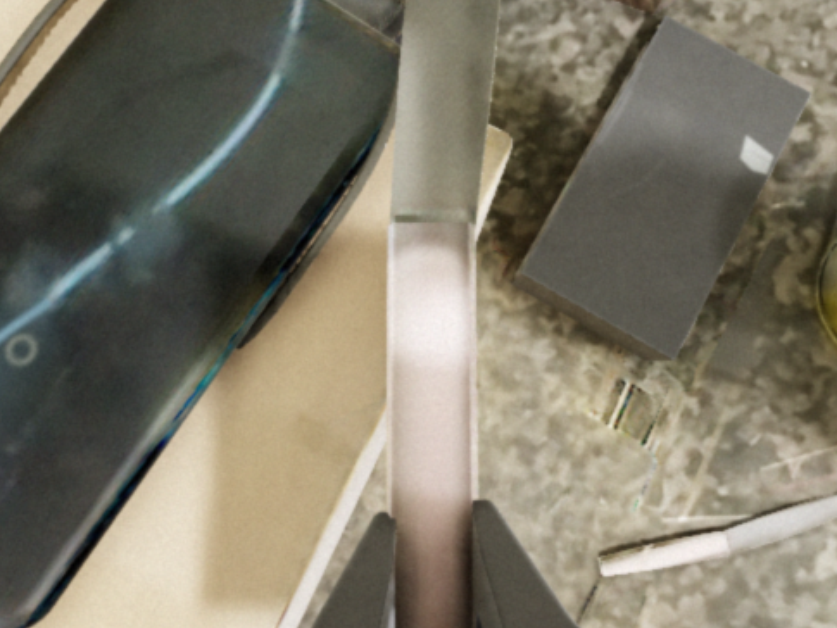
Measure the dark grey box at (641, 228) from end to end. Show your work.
Real span ≈ 19.3 cm
Edge pixels: (588, 328), (736, 53)
Apparent span = √((736 − 588)² + (328 − 53)²) = 312 px
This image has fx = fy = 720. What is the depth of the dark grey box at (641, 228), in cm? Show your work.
Depth = focal length × real span ÷ apparent span = 720 × 19.3 ÷ 312 = 44.5 cm
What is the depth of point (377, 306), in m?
0.160
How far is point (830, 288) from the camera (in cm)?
45.9
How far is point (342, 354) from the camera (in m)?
0.158
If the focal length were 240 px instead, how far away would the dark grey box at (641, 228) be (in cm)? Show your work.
Depth = focal length × real span ÷ apparent span = 240 × 19.3 ÷ 312 = 14.8 cm
